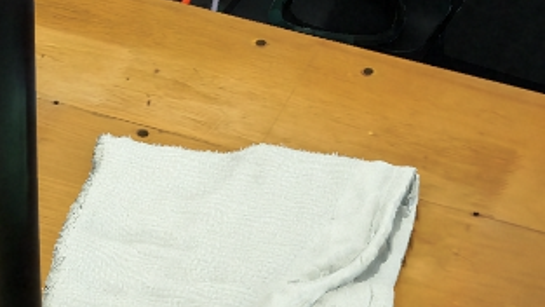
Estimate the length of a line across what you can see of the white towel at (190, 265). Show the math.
Actual span ~ 22.3 cm
Edge pixels: (54, 257), (396, 278)
Span in the image = sqrt((396 - 54)**2 + (278 - 257)**2) = 343 px
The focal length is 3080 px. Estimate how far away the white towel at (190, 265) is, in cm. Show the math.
Distance = focal length * actual span / span in the image = 3080 * 22.3 / 343 = 200.2 cm
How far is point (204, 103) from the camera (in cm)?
216.0
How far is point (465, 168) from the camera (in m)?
2.098
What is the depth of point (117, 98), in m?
2.167
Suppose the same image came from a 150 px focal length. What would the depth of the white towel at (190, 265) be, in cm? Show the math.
Distance = focal length * actual span / span in the image = 150 * 22.3 / 343 = 9.8 cm
